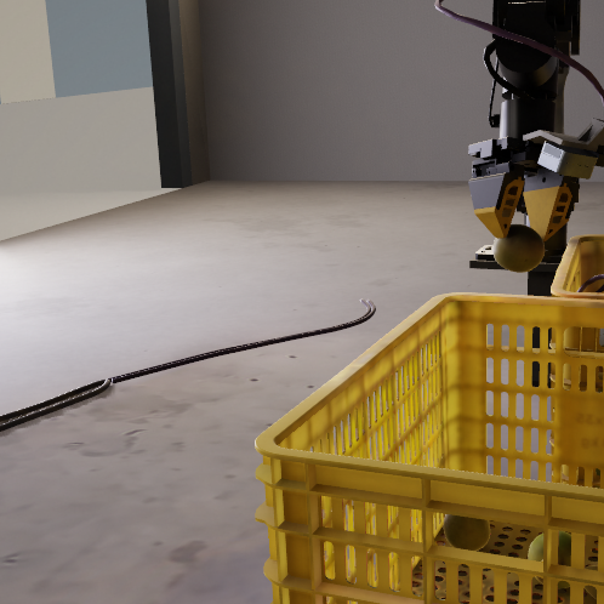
Q: How much distance lies between pixel x=514, y=415 and the fruit @ x=522, y=249, point to point (centimetres)?
A: approximately 19.0 cm
Q: Give me the depth of the fruit @ x=522, y=249. Use centimetres.
A: approximately 108.4 cm
Q: Depth estimate for pixel x=551, y=192, please. Use centimetres.
A: approximately 110.6 cm
Q: What depth would a depth sensor at the camera report for pixel x=574, y=456 (centimetres)?
A: approximately 113.2 cm
Q: Would you say pixel x=393, y=331 lies more than 170 cm from where the camera is?
A: no
Q: What's the z-distance of pixel x=518, y=110 from the camera (centimetres)?
A: approximately 109.0 cm
Q: From this vantage point, how far off is pixel x=514, y=415 (centimetres)?
A: approximately 114.9 cm
Q: Tell me how far it is between pixel x=540, y=161 and pixel x=551, y=192. Use centimetres.
A: approximately 7.1 cm
